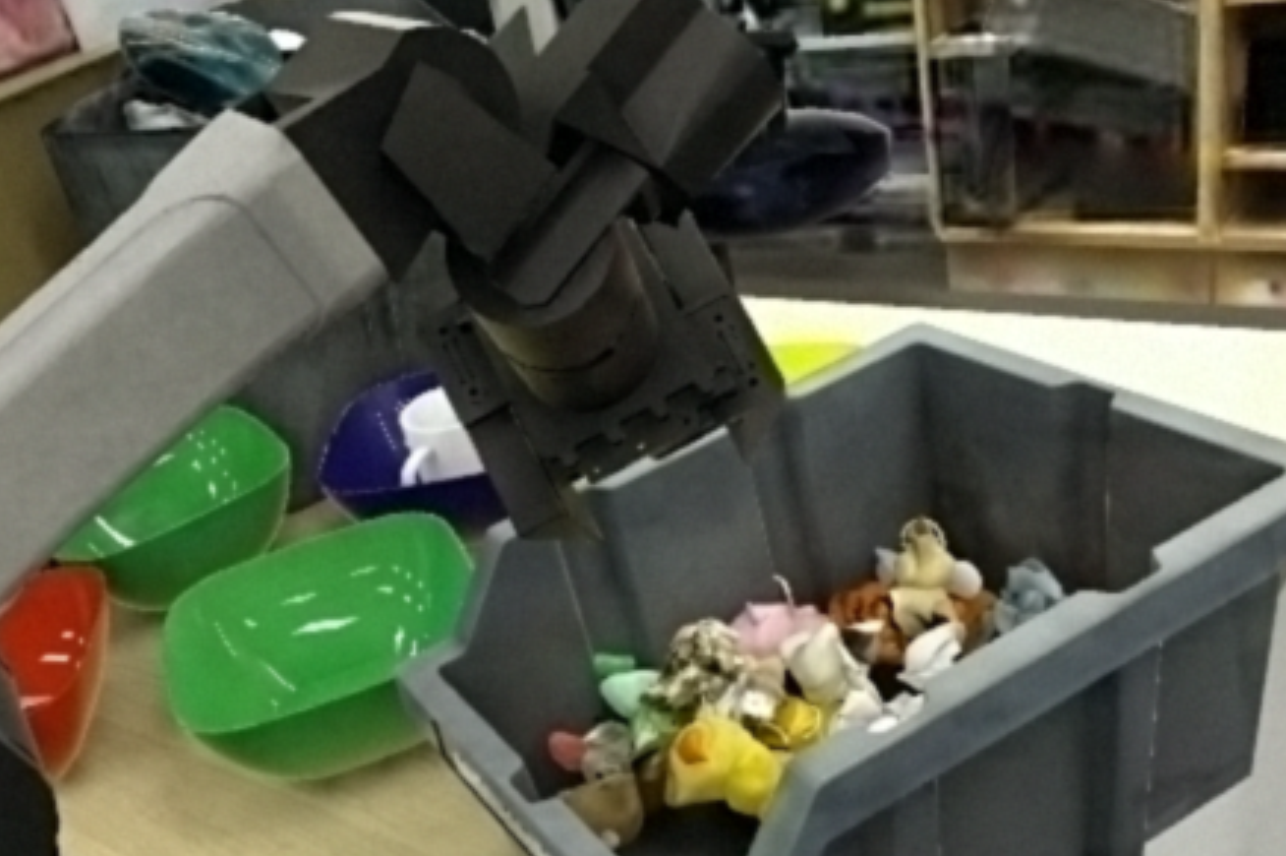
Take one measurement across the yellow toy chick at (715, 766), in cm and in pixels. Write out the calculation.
Physical span ≈ 4.2 cm
Opposite edges: (710, 799), (723, 717)
Apparent span = √((723 - 710)² + (799 - 717)²) = 83 px
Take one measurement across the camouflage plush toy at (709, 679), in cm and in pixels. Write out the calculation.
Physical span ≈ 6.5 cm
Opposite edges: (667, 655), (773, 717)
Apparent span = √((773 - 667)² + (717 - 655)²) = 123 px
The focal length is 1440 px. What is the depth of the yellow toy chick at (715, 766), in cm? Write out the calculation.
Depth = focal length × physical span / apparent span = 1440 × 4.2 / 83 = 72.9 cm
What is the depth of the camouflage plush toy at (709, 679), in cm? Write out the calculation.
Depth = focal length × physical span / apparent span = 1440 × 6.5 / 123 = 76.1 cm
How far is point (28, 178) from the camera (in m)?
1.289
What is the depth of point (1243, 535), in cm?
57.8
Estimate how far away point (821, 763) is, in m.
0.525
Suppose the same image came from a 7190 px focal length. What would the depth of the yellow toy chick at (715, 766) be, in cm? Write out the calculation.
Depth = focal length × physical span / apparent span = 7190 × 4.2 / 83 = 363.8 cm
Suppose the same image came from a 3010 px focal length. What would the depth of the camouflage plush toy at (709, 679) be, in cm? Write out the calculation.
Depth = focal length × physical span / apparent span = 3010 × 6.5 / 123 = 159.1 cm
